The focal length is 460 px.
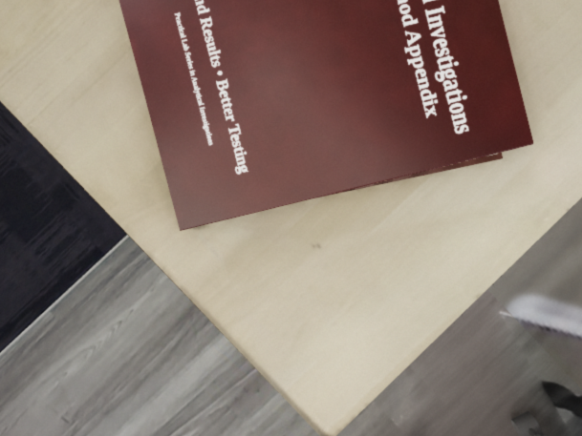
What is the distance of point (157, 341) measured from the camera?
1.240m

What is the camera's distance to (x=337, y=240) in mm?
336

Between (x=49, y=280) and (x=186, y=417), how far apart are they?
0.507 m

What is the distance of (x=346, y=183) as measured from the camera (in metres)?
0.297

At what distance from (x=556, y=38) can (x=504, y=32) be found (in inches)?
2.65

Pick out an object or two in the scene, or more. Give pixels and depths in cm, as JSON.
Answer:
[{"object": "dark red book", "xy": [261, 55], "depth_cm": 29.9}]

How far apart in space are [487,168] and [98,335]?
3.842 ft

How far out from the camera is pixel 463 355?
119.7 cm

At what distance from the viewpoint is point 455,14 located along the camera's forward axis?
0.956ft

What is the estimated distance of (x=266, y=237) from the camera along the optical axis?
33.9 centimetres

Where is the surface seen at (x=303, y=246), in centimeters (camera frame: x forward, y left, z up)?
(33.8, -1.2, -2.1)

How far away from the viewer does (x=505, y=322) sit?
1189mm

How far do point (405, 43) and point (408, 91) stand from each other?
31 mm

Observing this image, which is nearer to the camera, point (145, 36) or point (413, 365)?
point (145, 36)

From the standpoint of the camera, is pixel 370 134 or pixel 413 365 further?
pixel 413 365

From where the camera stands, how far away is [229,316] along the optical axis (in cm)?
34.2

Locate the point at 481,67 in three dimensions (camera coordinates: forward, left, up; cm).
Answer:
(29.1, -12.8, 10.0)
